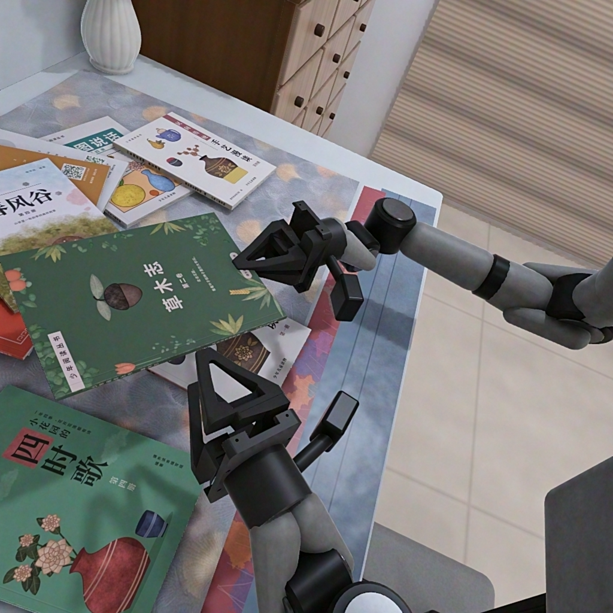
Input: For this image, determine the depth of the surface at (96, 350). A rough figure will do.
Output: Estimated at 42 cm.
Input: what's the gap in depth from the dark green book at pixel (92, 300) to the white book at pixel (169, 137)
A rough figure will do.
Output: Just about 39 cm.
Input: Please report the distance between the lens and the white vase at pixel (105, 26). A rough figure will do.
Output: 89 cm from the camera.
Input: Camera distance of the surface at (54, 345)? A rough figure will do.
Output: Roughly 42 cm.
